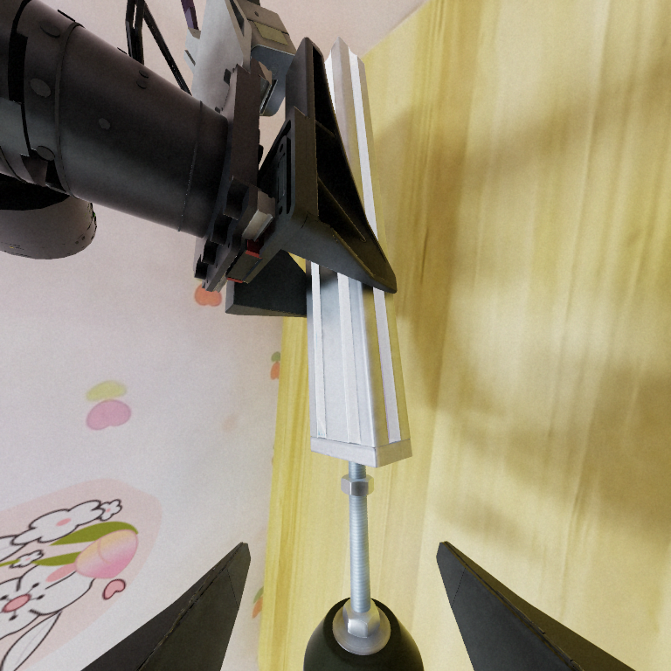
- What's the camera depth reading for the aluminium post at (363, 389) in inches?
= 4.9
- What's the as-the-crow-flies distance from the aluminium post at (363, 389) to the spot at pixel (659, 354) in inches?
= 7.2
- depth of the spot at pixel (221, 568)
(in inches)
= 3.0
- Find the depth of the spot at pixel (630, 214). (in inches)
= 6.1
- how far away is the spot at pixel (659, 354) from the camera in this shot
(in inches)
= 5.7
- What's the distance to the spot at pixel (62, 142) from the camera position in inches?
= 3.1
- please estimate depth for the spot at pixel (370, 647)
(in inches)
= 4.3
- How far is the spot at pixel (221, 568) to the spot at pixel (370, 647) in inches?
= 3.6
